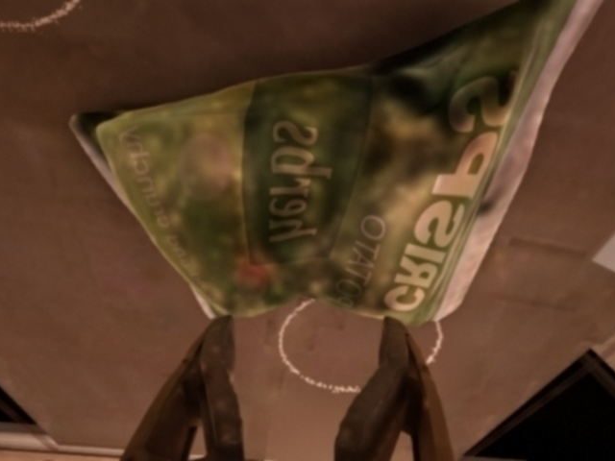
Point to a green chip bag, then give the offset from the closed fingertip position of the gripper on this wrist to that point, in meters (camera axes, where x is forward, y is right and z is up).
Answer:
[395,157], offset (-0.088, 0.024, 0.084)

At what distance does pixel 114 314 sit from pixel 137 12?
8.83 inches

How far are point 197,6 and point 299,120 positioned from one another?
9.6 centimetres

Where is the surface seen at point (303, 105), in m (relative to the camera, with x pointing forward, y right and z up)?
(0.066, -0.001, 0.035)

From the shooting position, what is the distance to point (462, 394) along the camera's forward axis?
10.57 inches

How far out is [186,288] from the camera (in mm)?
201

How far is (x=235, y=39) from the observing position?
11.6 centimetres

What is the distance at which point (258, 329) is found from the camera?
224mm

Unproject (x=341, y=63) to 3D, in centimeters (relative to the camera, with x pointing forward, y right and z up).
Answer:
(11.7, 1.7, 8.2)

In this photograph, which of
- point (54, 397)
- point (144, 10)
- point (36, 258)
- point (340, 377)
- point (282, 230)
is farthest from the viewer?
point (54, 397)

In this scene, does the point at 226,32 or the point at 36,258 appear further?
the point at 36,258

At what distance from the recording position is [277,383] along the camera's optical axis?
27.0 cm

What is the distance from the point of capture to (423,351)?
230 millimetres

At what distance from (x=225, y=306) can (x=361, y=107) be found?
5.31 inches

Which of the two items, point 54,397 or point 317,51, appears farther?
point 54,397

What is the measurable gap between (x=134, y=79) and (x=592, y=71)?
0.230 metres

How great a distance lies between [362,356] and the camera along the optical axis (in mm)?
239

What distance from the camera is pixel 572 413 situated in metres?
0.665
